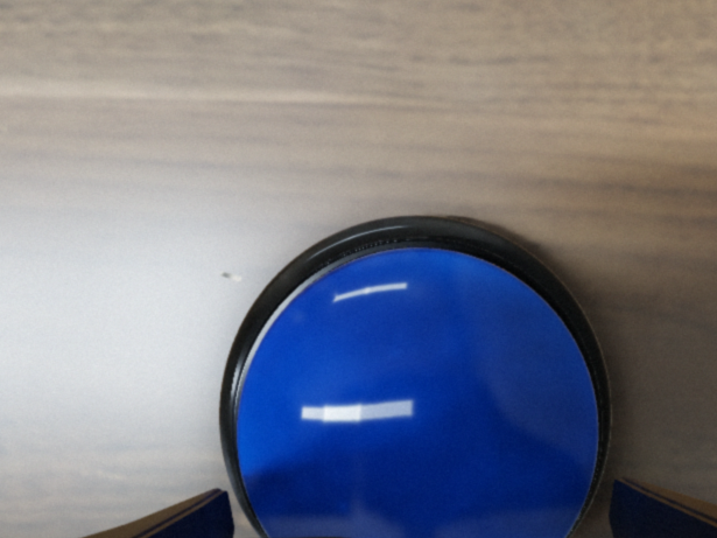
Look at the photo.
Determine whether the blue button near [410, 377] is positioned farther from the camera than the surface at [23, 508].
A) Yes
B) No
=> B
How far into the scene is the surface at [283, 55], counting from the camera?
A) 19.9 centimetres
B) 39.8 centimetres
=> A
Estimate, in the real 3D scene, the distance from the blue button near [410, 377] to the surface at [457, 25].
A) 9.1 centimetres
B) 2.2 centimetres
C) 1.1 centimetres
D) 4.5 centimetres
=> A
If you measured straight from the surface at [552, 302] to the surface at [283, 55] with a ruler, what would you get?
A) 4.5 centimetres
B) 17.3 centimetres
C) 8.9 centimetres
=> C
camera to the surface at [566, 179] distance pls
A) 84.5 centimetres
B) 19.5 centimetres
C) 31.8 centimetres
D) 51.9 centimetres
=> B
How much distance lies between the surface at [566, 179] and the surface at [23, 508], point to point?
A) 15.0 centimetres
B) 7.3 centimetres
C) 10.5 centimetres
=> A
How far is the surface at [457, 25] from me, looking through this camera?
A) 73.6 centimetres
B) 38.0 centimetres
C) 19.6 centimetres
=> C
